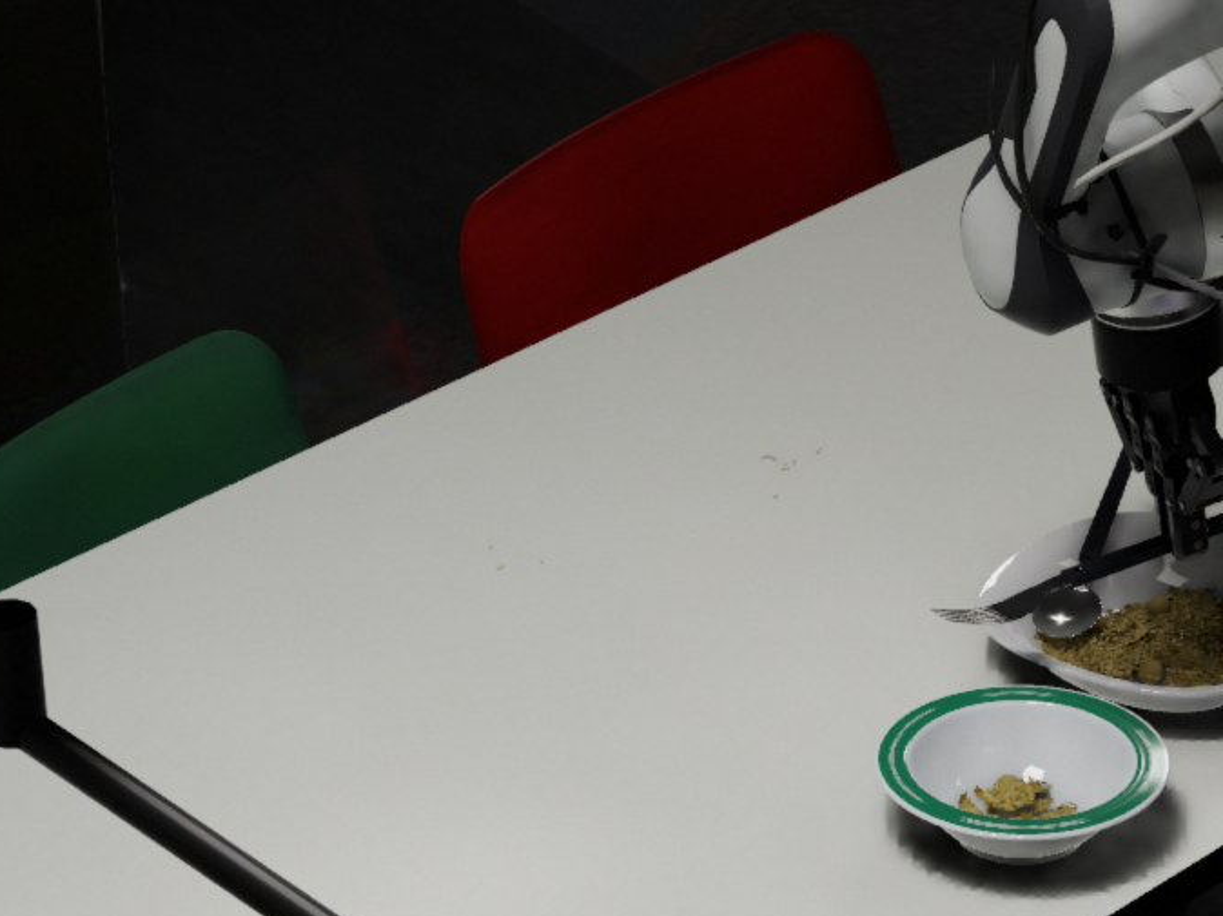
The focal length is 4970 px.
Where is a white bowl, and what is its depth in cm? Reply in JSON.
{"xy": [929, 769], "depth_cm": 283.8}
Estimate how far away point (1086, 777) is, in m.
2.845
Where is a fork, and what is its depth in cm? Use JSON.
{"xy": [1122, 555], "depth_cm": 288.9}
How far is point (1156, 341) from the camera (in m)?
2.788
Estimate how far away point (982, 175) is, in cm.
264.6
